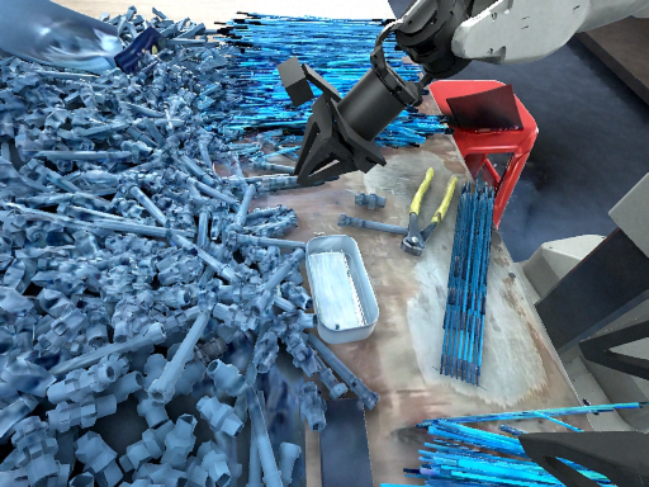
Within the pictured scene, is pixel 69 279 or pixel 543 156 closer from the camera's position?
pixel 69 279

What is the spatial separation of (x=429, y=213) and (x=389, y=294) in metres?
0.151

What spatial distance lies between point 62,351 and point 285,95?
44.8 cm

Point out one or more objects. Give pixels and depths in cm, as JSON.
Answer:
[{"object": "yellow handled end cutting pliers", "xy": [413, 244], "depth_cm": 47.2}, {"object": "dark grey block", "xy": [342, 416], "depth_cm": 33.5}, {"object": "blue-grey stem", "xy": [284, 180], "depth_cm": 45.9}, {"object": "dark rectangular sheet", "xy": [491, 109], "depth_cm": 119.1}]

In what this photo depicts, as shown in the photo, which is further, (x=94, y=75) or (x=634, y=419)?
(x=634, y=419)

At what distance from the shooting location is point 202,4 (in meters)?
0.901

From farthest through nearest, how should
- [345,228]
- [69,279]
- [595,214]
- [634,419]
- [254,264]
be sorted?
[595,214]
[634,419]
[345,228]
[254,264]
[69,279]

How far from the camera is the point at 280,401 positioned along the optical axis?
35.7 cm

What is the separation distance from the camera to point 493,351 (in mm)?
405

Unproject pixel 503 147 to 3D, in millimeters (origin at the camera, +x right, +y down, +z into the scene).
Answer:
(584, -312, 1205)

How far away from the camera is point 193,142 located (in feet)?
1.763

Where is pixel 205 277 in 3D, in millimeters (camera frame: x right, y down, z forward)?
(-124, 35, 388)

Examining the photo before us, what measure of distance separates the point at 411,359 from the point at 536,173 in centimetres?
174.2

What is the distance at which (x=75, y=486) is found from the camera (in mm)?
251

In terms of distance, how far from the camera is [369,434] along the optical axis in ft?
1.140

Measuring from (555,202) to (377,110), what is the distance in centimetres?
162.5

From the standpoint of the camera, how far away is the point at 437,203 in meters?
0.539

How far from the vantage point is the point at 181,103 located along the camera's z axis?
576mm
